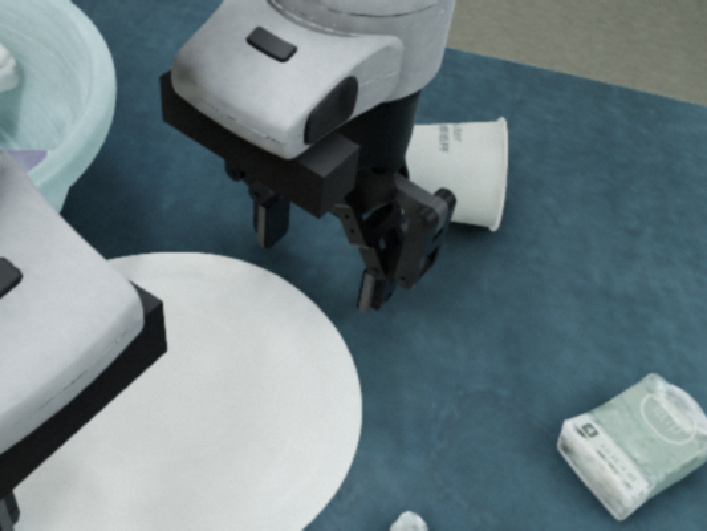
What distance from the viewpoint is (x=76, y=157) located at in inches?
17.94

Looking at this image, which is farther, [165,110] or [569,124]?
[569,124]

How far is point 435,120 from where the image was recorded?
68.3 centimetres

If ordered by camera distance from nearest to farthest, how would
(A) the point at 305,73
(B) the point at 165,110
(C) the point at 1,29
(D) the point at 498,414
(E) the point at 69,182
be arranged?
(A) the point at 305,73 < (B) the point at 165,110 < (E) the point at 69,182 < (D) the point at 498,414 < (C) the point at 1,29

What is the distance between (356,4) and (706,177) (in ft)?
1.424

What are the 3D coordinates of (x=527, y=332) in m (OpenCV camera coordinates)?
(0.108, 0.042, 0.554)

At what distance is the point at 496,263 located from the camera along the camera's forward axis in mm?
590

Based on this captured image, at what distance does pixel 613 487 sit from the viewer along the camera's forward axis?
46.5 cm

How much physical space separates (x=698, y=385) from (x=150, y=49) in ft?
1.501

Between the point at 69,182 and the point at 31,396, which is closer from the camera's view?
the point at 31,396

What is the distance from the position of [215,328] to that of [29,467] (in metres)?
0.234

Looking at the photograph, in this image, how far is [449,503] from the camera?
467mm

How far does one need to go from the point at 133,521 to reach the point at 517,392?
22.7cm

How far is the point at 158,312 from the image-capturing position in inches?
11.21

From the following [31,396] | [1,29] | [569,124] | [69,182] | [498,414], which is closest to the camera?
[31,396]

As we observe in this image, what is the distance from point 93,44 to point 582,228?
34.3 centimetres

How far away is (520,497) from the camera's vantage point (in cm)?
47.6

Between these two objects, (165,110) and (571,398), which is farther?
(571,398)

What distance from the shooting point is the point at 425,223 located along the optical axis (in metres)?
0.444

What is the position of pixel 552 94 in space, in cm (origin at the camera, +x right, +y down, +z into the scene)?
(16.3, -13.9, 73.0)

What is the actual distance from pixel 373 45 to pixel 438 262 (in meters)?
0.243

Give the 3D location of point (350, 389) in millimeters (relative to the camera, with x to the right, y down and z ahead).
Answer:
(-1, 69, 503)

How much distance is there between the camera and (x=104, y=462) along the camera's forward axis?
43.3 centimetres
